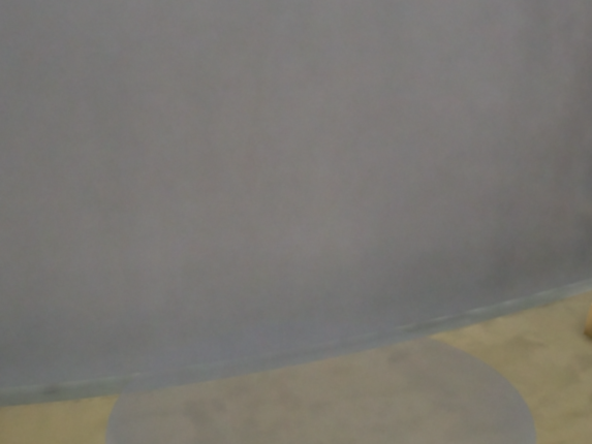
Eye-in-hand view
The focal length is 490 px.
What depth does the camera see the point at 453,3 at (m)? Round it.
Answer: about 0.31 m
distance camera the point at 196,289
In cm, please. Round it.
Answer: about 30 cm
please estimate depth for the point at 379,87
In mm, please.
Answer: about 307 mm
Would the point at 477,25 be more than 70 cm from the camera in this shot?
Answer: no
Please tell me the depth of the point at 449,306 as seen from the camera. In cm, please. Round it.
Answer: about 38 cm
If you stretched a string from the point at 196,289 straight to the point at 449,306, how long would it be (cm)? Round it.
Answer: about 20 cm
